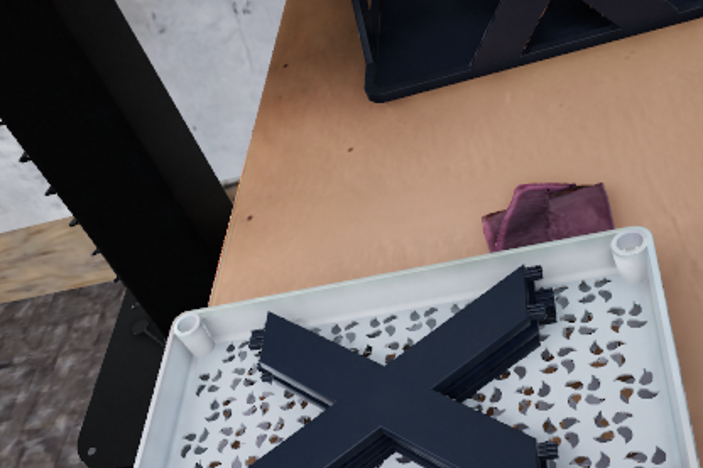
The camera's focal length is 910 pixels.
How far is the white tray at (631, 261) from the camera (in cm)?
49.6
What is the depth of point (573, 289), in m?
0.50
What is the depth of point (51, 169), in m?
1.07
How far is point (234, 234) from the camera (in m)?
0.71
